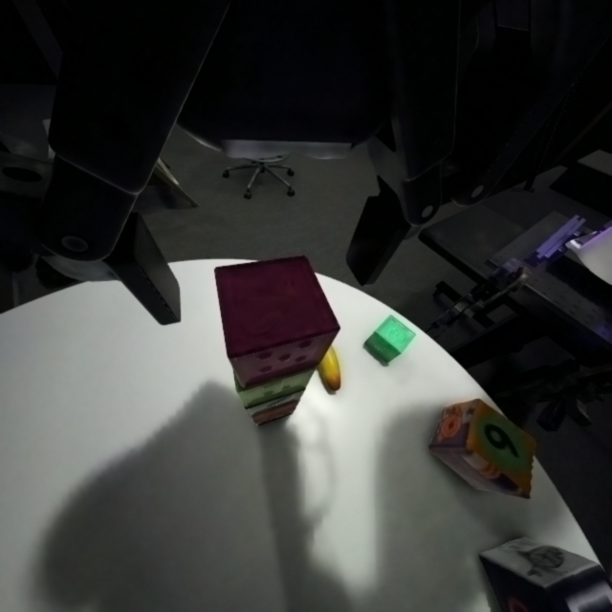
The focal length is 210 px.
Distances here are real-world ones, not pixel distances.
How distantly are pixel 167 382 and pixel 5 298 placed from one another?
1445 millimetres

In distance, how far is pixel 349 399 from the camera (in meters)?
0.342

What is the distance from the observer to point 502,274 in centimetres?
38.9

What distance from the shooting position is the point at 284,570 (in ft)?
0.757

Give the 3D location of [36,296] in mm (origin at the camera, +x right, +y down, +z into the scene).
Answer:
(-1419, -48, 1111)

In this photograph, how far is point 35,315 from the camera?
35.0 centimetres

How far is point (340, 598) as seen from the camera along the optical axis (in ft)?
0.739

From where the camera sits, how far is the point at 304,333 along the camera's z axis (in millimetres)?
99

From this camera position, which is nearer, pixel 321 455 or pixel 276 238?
pixel 321 455

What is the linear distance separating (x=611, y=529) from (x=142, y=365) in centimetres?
187.3

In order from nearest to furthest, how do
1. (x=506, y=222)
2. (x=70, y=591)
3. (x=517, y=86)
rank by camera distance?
(x=517, y=86) < (x=70, y=591) < (x=506, y=222)

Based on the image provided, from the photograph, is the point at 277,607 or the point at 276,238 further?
the point at 276,238

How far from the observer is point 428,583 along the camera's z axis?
240mm

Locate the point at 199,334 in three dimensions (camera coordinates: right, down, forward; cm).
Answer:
(-18.7, 4.9, 37.0)

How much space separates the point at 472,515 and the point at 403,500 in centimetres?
9.5

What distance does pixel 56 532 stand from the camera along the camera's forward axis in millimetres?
224

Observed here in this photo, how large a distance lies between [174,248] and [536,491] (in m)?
1.808
